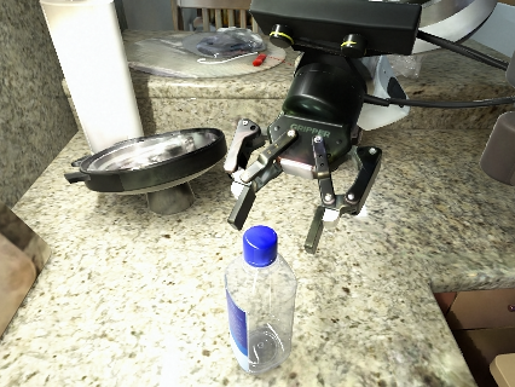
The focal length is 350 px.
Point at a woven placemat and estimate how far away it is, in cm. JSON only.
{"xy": [168, 48], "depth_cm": 94.0}
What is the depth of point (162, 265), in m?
0.50
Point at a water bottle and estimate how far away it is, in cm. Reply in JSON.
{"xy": [258, 298], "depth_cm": 30.0}
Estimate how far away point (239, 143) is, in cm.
32.8
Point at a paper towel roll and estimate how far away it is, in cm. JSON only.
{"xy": [81, 63], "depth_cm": 58.2}
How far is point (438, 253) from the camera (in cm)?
54.4
